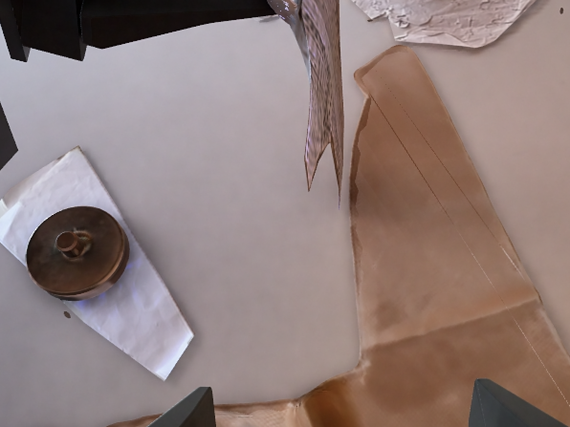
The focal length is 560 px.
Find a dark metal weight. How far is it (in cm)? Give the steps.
Pixel: (57, 259)
Edges: (42, 288), (113, 217)
Apparent span = sqrt((113 - 42)**2 + (288 - 217)**2) = 100 px
Real span ~ 6.8 cm
Depth = focal length * real span / apparent span = 560 * 6.8 / 100 = 38.1 cm
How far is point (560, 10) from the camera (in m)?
0.482
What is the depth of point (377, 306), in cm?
38.5
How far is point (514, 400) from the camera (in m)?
0.105
